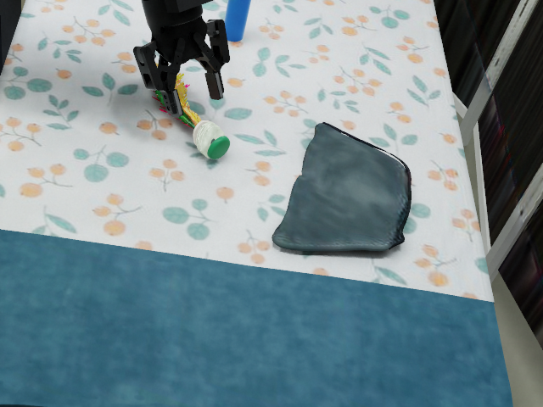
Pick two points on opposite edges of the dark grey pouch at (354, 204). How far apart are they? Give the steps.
True size: about 16.0 cm
Edges: (295, 181), (404, 224)
Size in pixels = sqrt((404 - 295)^2 + (224 - 181)^2) = 117 px
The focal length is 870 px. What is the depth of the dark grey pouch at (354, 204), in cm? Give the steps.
Distance = focal length * true size / size in pixels = 870 * 16.0 / 117 = 119.0 cm
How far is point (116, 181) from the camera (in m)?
1.148
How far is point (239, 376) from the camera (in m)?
0.988
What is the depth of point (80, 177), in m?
1.141
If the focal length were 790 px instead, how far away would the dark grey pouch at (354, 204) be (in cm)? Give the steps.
Distance = focal length * true size / size in pixels = 790 * 16.0 / 117 = 108.0 cm
